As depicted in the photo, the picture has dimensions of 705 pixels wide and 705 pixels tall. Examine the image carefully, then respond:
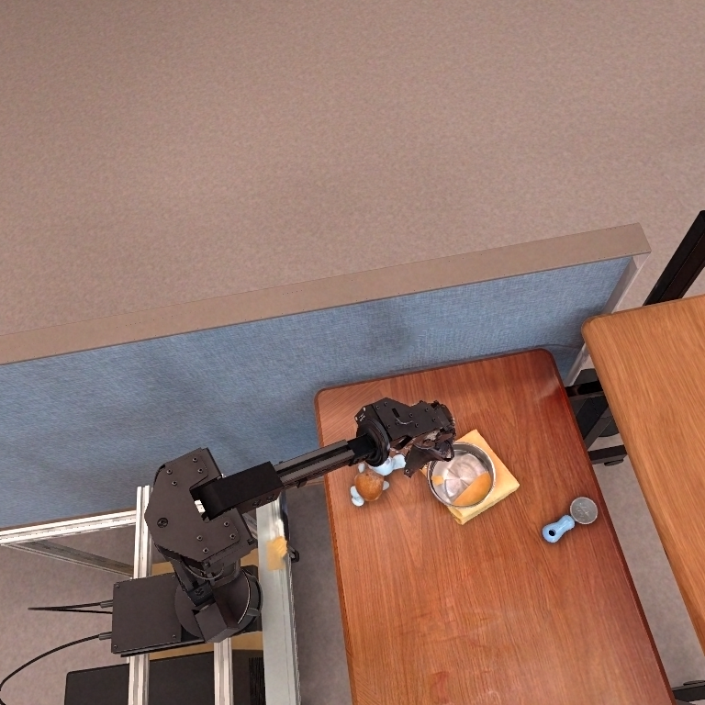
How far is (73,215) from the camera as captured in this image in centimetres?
208.0

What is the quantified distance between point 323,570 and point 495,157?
54.58 inches

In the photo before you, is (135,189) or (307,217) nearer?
(307,217)

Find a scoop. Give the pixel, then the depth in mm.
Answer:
(584, 510), 844 mm

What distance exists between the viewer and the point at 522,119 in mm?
2005

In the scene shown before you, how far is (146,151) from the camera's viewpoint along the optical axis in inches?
85.52

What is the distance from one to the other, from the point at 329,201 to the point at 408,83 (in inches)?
22.89

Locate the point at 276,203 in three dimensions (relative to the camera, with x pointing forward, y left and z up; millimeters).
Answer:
(1985, 254, 500)

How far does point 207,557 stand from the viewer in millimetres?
488

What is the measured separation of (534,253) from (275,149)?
5.022ft

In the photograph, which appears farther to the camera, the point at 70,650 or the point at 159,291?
the point at 159,291

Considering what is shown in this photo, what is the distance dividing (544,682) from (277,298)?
0.607 m

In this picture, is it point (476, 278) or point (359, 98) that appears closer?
point (476, 278)

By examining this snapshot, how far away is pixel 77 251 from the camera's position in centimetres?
200.7

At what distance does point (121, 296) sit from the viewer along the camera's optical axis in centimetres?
189.9

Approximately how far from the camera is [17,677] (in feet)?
4.731

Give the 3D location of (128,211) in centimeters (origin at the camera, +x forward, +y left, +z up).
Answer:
(205.4, 77.5, 48.8)

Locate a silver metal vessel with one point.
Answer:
[466,453]

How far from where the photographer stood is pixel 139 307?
6.140 ft
